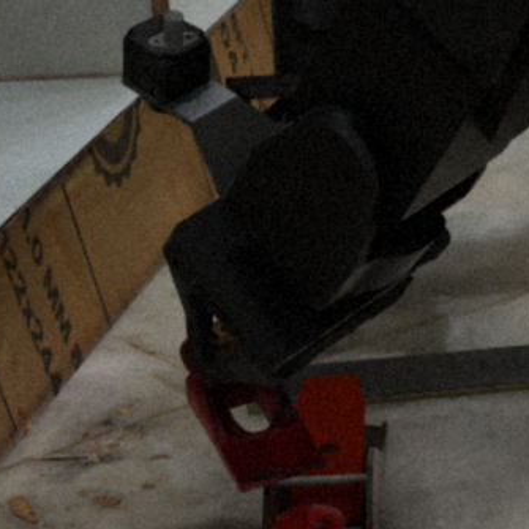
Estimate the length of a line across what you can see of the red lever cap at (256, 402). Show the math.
True size ~ 3.8 cm
Endpoints: (205, 431), (284, 387)
Size in the image = sqrt((284 - 205)**2 + (431 - 387)**2) = 90 px
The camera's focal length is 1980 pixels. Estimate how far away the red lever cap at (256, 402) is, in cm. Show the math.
Distance = focal length * true size / size in the image = 1980 * 3.8 / 90 = 83.6 cm
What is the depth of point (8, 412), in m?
1.00
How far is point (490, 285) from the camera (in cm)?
118.0
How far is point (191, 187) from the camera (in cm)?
131.9
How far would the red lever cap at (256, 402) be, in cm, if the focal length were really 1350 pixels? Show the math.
Distance = focal length * true size / size in the image = 1350 * 3.8 / 90 = 57.0 cm
